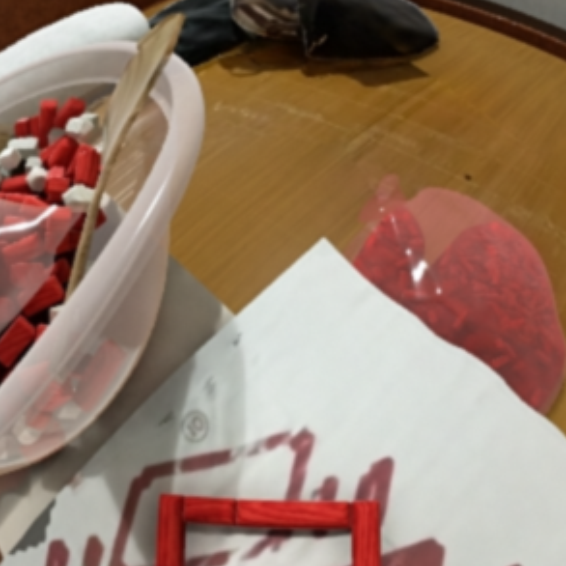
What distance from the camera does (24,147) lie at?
6.53 inches

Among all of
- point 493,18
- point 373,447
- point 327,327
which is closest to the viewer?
point 373,447

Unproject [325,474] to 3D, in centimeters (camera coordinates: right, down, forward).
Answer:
(1.1, 5.2, 10.9)

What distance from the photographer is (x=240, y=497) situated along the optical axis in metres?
0.109

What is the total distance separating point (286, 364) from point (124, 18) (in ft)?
3.683

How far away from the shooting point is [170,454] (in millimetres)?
119

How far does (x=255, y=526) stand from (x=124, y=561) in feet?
0.143

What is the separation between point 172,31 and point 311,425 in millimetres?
130

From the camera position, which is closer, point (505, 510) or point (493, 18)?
point (505, 510)

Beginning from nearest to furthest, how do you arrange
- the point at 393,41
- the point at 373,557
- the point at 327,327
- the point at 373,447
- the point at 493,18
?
the point at 373,557 → the point at 373,447 → the point at 327,327 → the point at 393,41 → the point at 493,18

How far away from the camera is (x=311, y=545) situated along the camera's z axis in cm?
9.9

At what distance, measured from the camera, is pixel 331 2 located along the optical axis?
2.688 ft

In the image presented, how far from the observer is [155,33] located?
0.430 ft

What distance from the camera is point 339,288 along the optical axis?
142mm

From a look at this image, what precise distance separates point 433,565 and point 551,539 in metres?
0.035

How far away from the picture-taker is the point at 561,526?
0.281 ft

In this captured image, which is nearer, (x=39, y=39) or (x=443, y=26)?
(x=39, y=39)

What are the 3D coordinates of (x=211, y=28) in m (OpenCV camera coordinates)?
(-0.200, -0.645, 0.956)

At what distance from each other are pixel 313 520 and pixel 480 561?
0.047 m

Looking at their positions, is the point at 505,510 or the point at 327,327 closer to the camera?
the point at 505,510

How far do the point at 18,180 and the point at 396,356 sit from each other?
0.167 meters

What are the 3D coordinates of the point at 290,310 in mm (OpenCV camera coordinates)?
(3, 9, 141)

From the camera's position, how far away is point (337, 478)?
0.354ft
